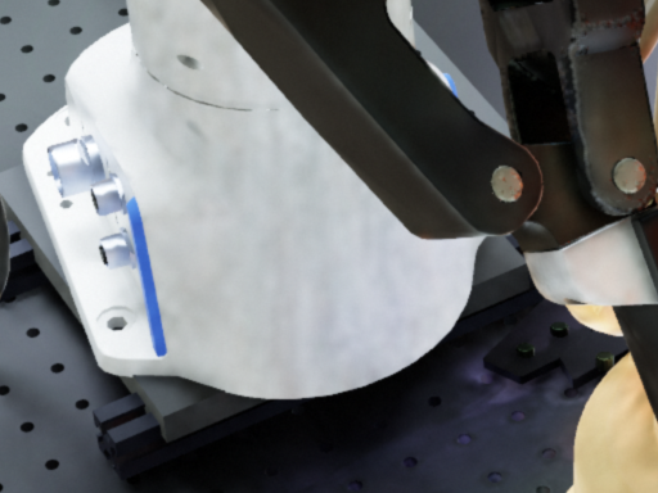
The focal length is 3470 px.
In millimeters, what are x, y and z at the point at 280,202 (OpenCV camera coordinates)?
(-19, -17, 1347)

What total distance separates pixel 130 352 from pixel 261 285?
0.241 feet

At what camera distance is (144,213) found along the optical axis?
136.7cm

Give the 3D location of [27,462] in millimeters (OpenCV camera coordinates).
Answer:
(-124, 89, 1429)

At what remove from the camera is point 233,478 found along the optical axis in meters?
1.414

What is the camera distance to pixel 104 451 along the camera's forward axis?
142.4cm

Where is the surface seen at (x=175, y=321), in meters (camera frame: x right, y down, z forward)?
(-0.062, 0.030, 1.395)

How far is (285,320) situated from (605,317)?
0.796 metres

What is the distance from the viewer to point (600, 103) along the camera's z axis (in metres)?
0.511

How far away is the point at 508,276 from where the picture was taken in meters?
1.447

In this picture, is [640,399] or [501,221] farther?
[640,399]

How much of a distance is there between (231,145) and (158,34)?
0.053 metres

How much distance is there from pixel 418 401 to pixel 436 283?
0.191 feet

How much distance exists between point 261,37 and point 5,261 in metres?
0.914

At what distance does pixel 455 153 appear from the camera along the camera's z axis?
50.4cm

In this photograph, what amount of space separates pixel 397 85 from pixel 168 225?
0.869m

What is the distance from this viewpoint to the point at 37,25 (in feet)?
5.388

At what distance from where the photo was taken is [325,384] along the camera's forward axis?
1.395 meters

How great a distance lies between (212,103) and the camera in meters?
1.321

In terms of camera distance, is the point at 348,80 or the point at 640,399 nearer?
the point at 348,80
